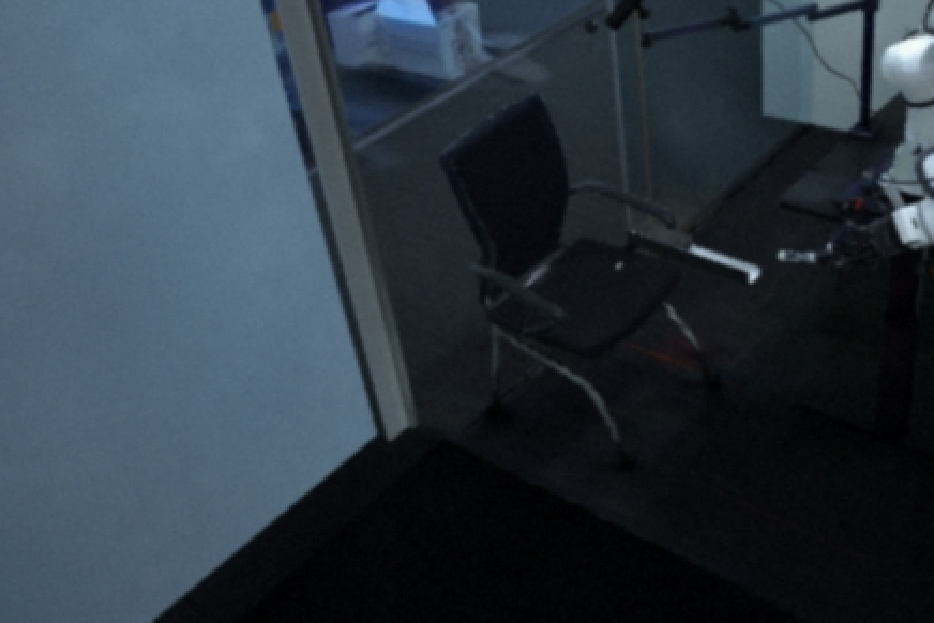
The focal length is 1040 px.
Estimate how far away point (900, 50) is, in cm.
238.5
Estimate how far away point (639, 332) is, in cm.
356.3
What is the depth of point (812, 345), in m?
3.395
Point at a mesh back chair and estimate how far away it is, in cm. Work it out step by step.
Pixel: (519, 178)
Endpoints: (518, 101), (625, 470)
Apparent size = √((625 - 518)² + (470 - 101)²) = 384 px
Real size ≈ 112.5 cm
Distance from the camera = focal length · real size / apparent size = 1040 · 112.5 / 384 = 304.7 cm
